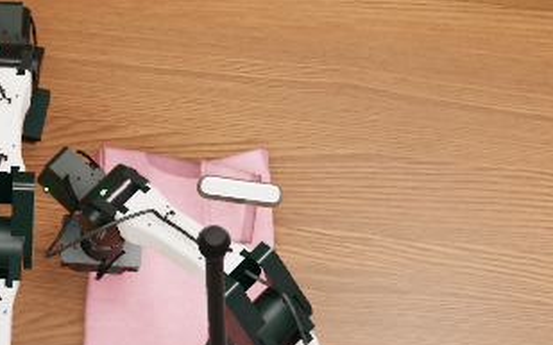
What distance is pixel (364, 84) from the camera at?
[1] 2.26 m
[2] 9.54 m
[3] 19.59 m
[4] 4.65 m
4
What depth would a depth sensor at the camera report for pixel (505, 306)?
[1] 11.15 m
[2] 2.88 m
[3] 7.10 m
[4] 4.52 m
4
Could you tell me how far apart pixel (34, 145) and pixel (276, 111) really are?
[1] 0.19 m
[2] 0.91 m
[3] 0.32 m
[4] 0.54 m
3
